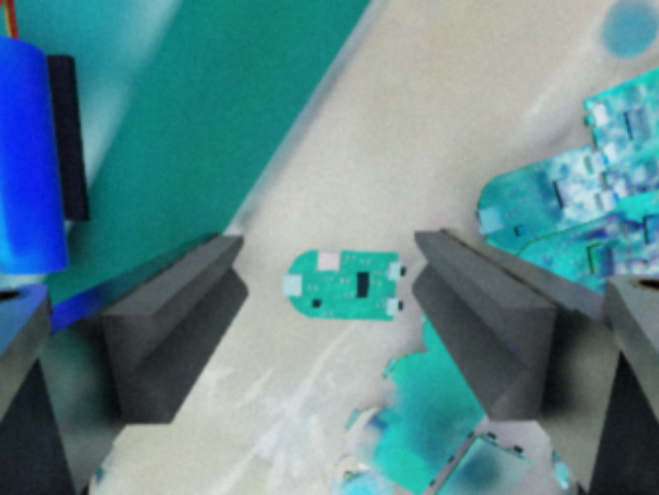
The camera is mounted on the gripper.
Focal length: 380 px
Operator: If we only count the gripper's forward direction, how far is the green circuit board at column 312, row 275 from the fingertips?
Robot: Still 0.8 centimetres.
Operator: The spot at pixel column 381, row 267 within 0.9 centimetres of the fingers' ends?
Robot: no
